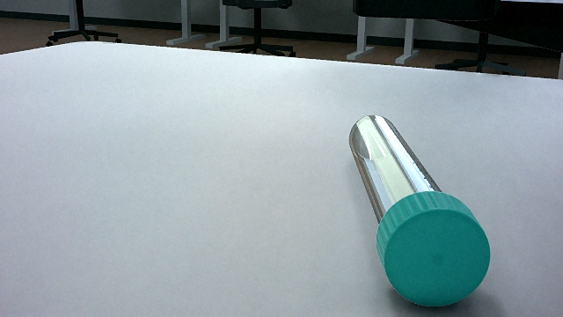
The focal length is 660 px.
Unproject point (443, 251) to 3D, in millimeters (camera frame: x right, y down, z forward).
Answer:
(32, 18, 128)

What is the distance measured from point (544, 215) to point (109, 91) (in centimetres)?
21.9

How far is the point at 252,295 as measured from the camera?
13.5 centimetres

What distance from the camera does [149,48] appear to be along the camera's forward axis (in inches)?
18.31

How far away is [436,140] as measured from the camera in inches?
9.86

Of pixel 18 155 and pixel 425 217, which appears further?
pixel 18 155

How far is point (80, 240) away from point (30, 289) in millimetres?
24

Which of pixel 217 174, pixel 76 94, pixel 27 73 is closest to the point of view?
pixel 217 174

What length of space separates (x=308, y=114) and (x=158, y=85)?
0.094 meters

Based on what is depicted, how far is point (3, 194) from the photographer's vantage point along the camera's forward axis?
18.7 centimetres

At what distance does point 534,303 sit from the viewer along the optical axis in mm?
134

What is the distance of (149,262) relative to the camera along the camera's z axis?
148 millimetres

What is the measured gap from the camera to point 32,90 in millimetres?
323

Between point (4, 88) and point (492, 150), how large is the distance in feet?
0.763

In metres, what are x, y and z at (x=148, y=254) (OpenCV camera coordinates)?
(-0.031, 0.022, 0.151)

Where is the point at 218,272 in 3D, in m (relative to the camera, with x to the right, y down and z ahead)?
(-0.014, 0.025, 0.144)

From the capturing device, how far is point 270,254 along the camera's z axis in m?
0.153

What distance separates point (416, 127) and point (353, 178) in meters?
0.073

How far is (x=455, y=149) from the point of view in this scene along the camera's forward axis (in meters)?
0.240

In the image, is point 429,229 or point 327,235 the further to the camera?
point 327,235

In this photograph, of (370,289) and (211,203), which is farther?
(211,203)

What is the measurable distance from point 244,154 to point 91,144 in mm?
56

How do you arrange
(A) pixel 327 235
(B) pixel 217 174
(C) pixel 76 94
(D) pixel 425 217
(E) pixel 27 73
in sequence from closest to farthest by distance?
(D) pixel 425 217 < (A) pixel 327 235 < (B) pixel 217 174 < (C) pixel 76 94 < (E) pixel 27 73
